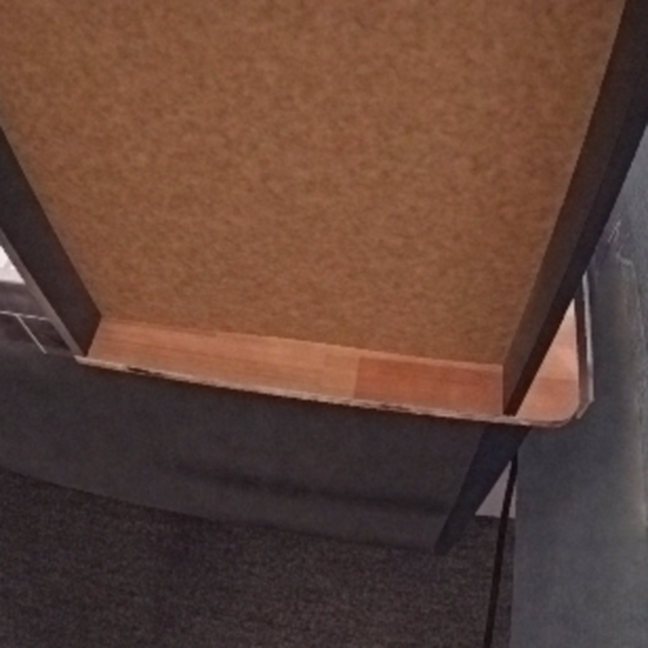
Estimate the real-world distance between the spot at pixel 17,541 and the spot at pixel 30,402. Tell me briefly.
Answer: roughly 422 mm
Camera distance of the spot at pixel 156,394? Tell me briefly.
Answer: It's about 548 mm away.
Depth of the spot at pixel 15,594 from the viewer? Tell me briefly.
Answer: Roughly 874 mm from the viewpoint.
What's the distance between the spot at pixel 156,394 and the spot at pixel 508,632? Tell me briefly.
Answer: I'd say 620 mm.
